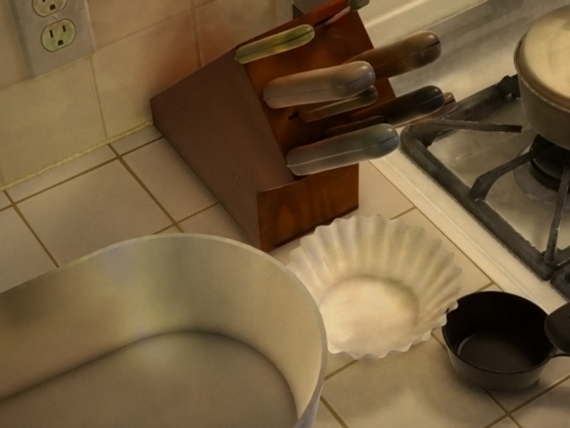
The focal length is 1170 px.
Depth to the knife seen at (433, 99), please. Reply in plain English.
Its depth is about 31.6 inches.
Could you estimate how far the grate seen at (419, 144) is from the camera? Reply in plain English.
I'd estimate 45.1 inches.
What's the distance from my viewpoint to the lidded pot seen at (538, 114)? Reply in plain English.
Looks like 42.9 inches.
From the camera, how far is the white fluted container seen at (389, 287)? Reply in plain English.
Roughly 39.9 inches from the viewpoint.
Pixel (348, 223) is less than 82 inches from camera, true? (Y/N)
Y
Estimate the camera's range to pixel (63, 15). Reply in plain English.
The depth is 40.6 inches.
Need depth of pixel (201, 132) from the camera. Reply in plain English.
It's roughly 41.3 inches from the lens.
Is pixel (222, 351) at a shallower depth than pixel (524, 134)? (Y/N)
Y
